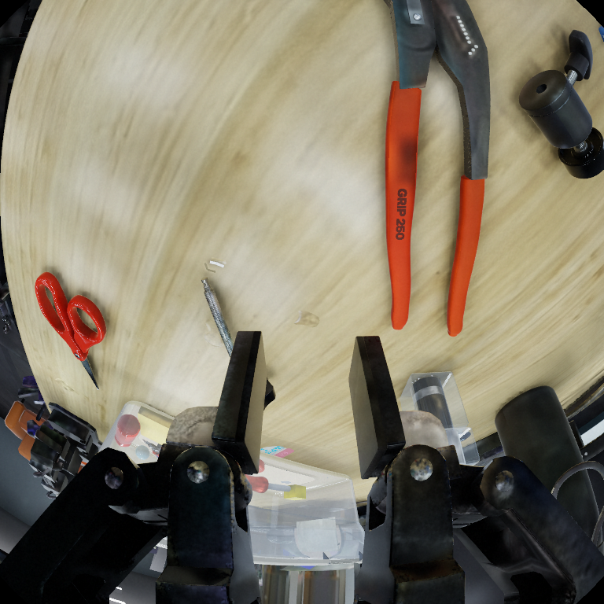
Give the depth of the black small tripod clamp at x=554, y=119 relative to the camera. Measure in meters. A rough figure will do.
about 0.06 meters
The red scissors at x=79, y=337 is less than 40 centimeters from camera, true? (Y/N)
Y
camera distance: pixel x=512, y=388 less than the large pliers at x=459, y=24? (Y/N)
N
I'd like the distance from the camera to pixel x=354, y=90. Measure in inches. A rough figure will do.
about 4 inches
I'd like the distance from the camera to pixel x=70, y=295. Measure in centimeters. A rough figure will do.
about 17 centimeters
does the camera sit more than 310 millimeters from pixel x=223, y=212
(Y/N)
N
